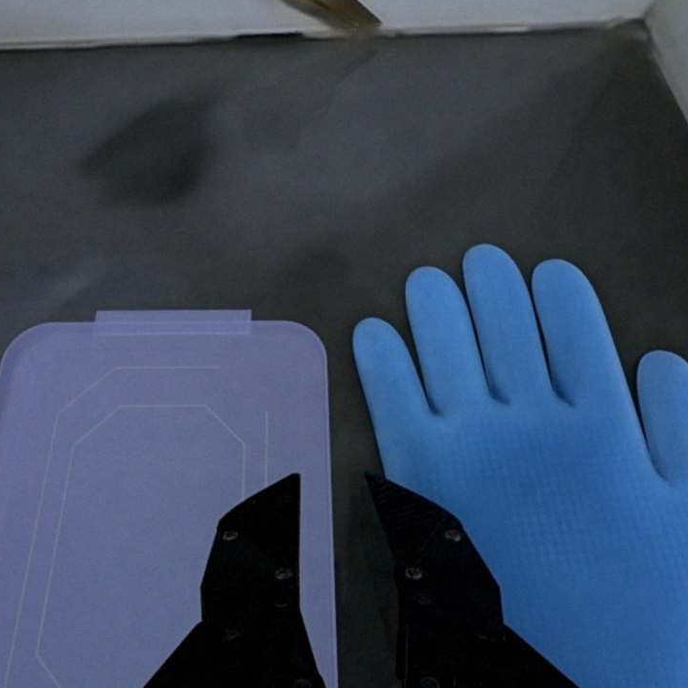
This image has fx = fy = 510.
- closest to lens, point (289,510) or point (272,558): point (272,558)
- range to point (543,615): 0.189 meters
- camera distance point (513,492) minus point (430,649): 0.106 meters
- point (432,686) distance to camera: 0.092 meters
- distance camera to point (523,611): 0.189 meters
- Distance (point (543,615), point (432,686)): 0.118 meters
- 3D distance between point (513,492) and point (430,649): 0.117 meters
